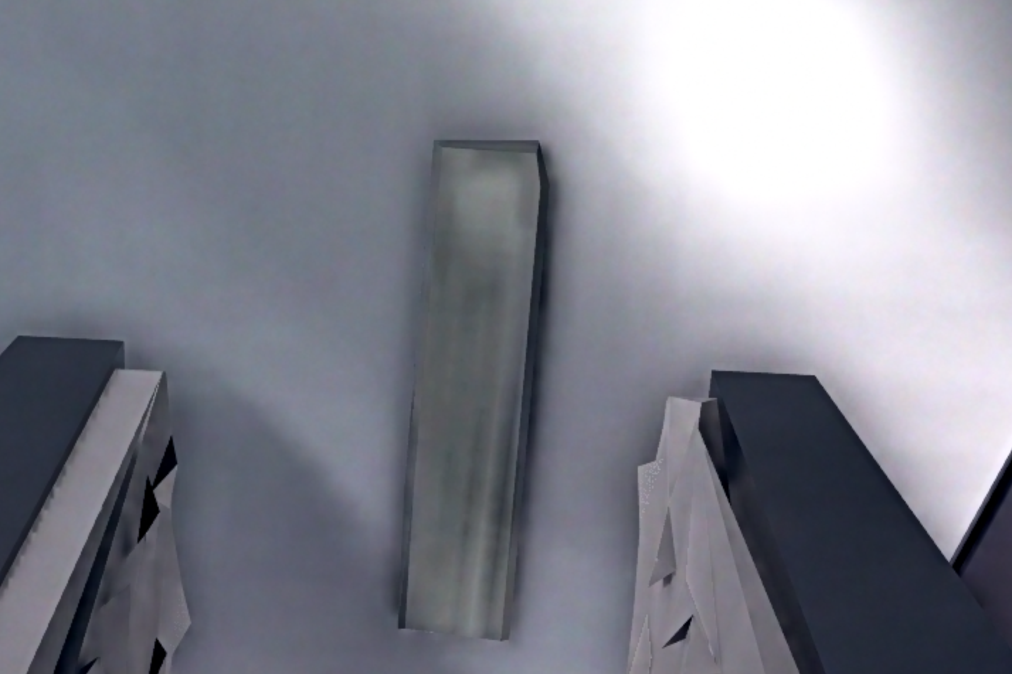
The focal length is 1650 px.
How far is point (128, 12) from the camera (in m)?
0.07
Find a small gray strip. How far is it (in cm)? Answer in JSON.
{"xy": [454, 401], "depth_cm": 7.8}
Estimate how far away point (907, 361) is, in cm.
8.0
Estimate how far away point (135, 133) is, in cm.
7.6
